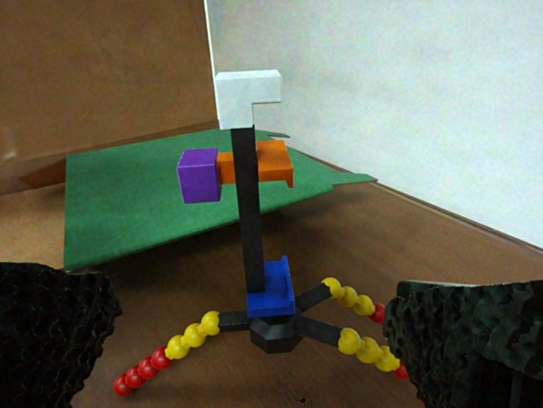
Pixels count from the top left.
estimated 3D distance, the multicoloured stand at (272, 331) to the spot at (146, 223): 135 mm
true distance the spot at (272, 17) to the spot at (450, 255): 450 mm
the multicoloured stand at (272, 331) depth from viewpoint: 179 mm
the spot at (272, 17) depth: 541 mm
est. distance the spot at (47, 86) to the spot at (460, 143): 654 mm
